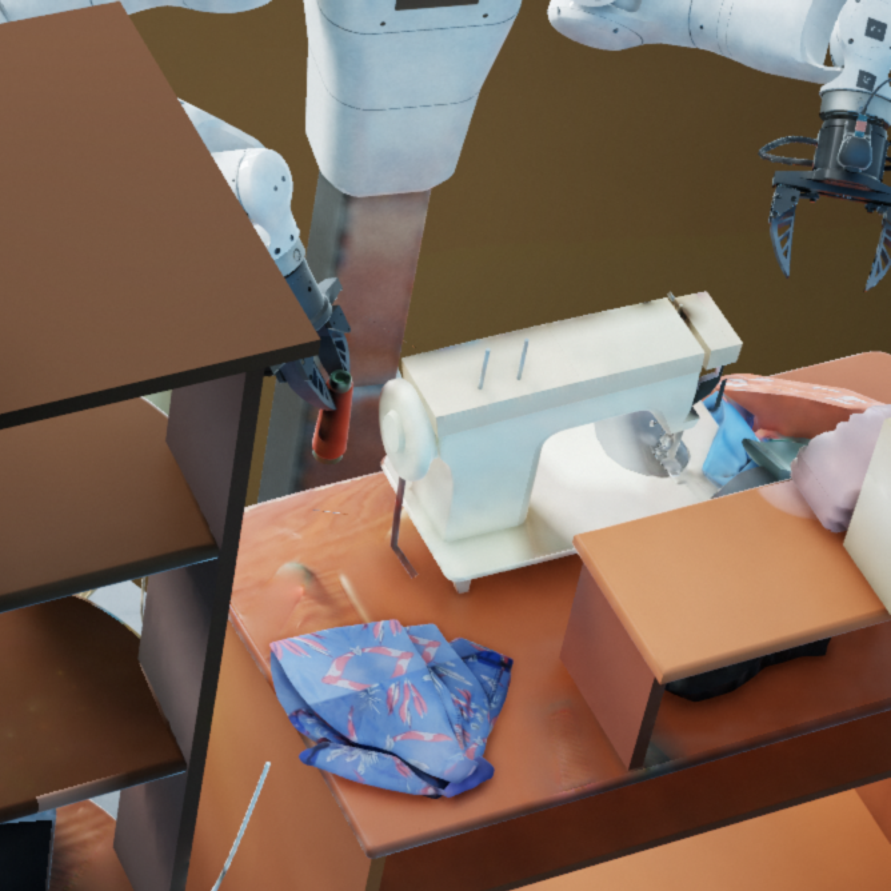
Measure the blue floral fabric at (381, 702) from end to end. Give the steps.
Real span ≈ 22.7 cm
Edge pixels: (273, 683), (495, 722)
Span in pixels = sqrt((495 - 273)^2 + (722 - 683)^2) = 225 px
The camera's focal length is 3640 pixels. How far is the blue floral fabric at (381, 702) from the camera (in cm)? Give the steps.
Depth = focal length * real span / span in pixels = 3640 * 22.7 / 225 = 367.2 cm
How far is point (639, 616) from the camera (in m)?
3.54
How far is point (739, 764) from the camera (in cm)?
390.8
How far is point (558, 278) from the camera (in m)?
5.16
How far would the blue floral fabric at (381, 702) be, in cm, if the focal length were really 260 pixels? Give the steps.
Depth = focal length * real span / span in pixels = 260 * 22.7 / 225 = 26.2 cm
